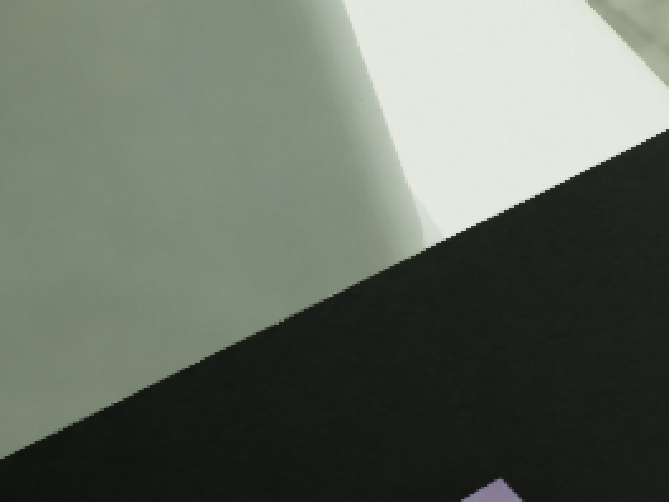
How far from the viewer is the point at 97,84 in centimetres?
100.9

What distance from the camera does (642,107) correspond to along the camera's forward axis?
149.0 centimetres

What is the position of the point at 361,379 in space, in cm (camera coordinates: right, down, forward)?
(0.5, 2.4, 85.3)

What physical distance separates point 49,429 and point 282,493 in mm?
195

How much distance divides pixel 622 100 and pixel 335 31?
465 millimetres

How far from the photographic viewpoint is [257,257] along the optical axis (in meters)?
1.038

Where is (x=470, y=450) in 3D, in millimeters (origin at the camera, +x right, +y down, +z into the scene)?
(25, 37, 839)

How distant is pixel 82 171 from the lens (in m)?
1.012

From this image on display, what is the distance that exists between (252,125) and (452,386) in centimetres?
19.3

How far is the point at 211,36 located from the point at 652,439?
0.719ft

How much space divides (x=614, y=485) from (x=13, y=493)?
112 mm

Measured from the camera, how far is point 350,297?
2.843ft

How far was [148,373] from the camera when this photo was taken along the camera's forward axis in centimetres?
103.1

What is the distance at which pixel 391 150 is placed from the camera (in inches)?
41.56

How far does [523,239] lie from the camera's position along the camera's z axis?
0.874m

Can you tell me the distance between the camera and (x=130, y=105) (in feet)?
3.328

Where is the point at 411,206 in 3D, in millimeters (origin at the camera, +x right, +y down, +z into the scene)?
(18, -11, 1062)
